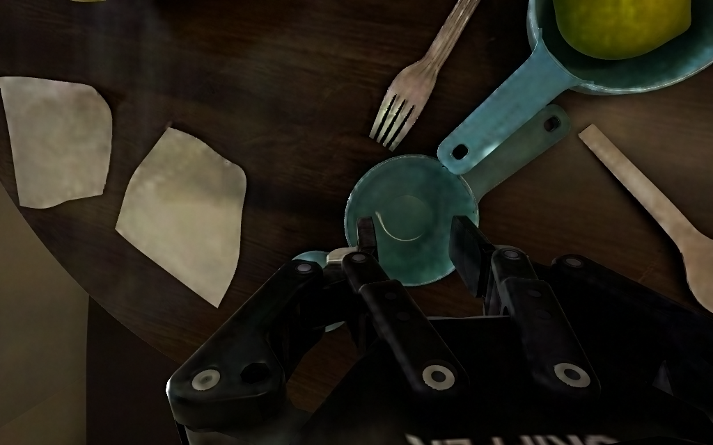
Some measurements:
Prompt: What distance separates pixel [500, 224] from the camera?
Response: Around 24.5cm

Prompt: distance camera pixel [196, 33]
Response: Around 27.1cm

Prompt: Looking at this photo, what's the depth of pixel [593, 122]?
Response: Around 21.9cm

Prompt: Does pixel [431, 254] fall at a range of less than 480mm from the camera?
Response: Yes

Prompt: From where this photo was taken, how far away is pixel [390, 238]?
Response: Around 25.4cm

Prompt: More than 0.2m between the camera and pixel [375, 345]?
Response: No

